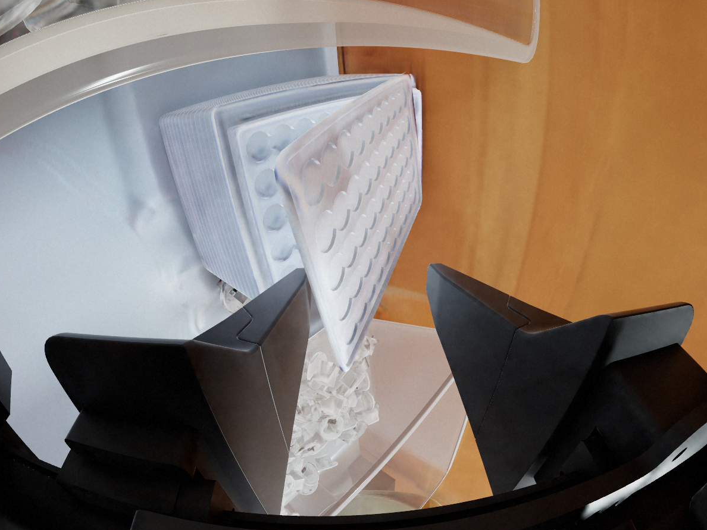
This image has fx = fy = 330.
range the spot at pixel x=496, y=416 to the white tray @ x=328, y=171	8.0 cm
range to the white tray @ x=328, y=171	9.5 cm
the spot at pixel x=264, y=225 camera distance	13.4 cm
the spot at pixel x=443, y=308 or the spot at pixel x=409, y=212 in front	The spot at pixel x=443, y=308
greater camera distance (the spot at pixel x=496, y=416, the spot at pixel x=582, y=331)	The spot at pixel x=496, y=416
